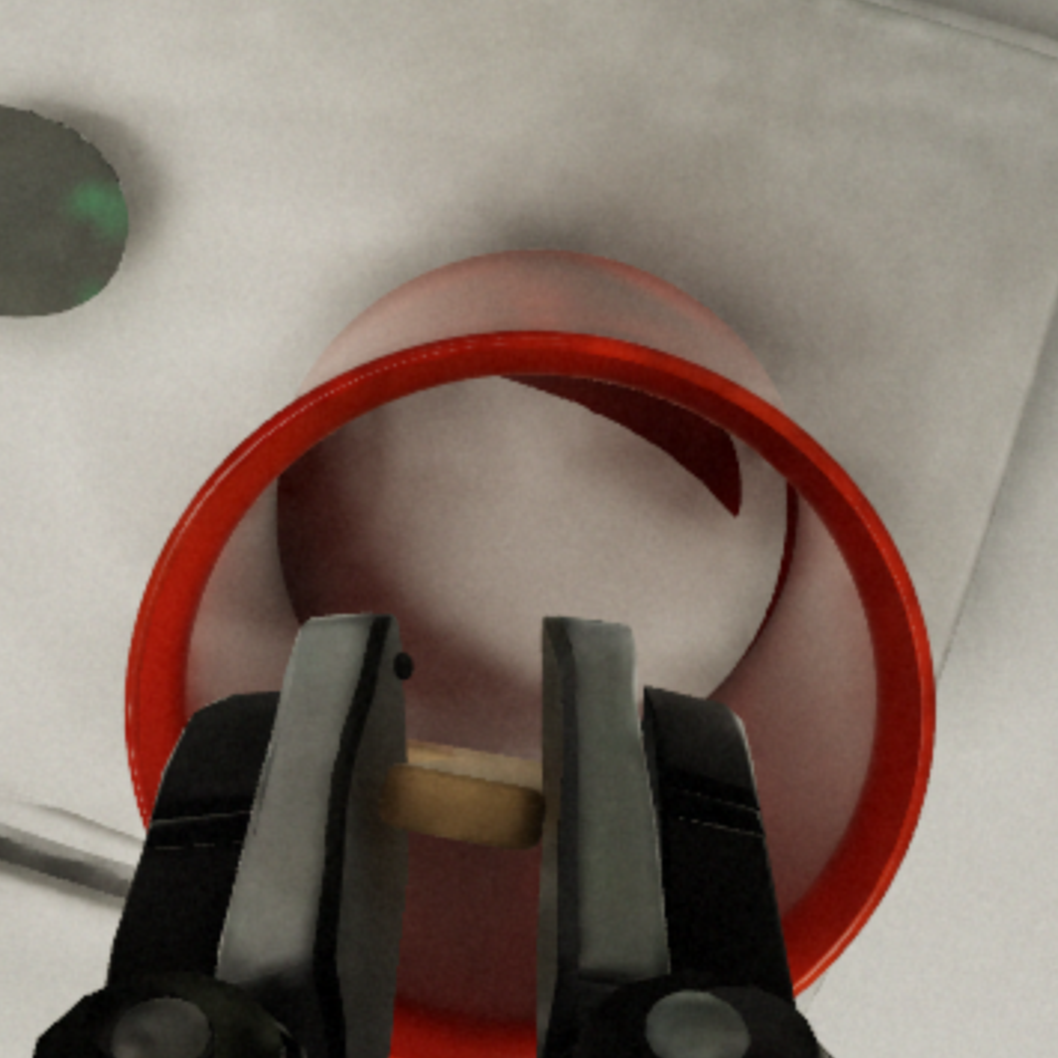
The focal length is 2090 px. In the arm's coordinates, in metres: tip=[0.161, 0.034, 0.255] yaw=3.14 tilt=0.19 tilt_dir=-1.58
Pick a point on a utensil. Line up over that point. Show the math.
Utensil: pixel (13, 222)
Where the gripper would land: (522, 271)
Error right in the picture ≈ -0.071 m
Error up in the picture ≈ 0.009 m
Picture right, in the arm's axes = (cos(yaw), sin(yaw)) = (cos(3.14), sin(3.14)) = (-1.000, 0.002)
Picture up, in the arm's axes = (-sin(yaw), cos(yaw)) = (-0.002, -1.000)
Move = error right · picture right + error up · picture up = -0.071 · (-1.000, 0.002) + 0.009 · (-0.002, -1.000) = (0.071, -0.009) m
Goal = tip + move = (0.161, 0.034) + (0.071, -0.009) = (0.232, 0.025) m
Distance to move = √(0.071² + (-0.009)²) = 0.072 m
Lined up to begin with (within 0.02 m)? 0.072 ≥ 0.02, so no
